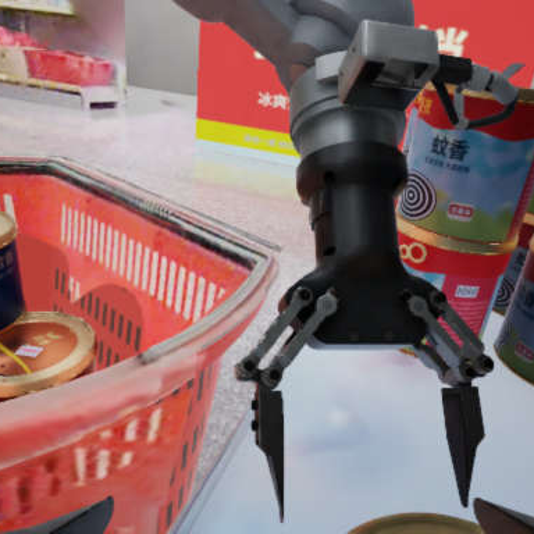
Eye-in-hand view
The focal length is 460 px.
Question: Could you work out the full three-part move from my fingertips to the spot at (x=352, y=181)?
Answer: The spot at (x=352, y=181) is 37 millimeters right, 121 millimeters up and 119 millimeters forward.

Question: How far from the tips of my gripper is the spot at (x=181, y=491)?
Answer: Close to 335 millimeters.

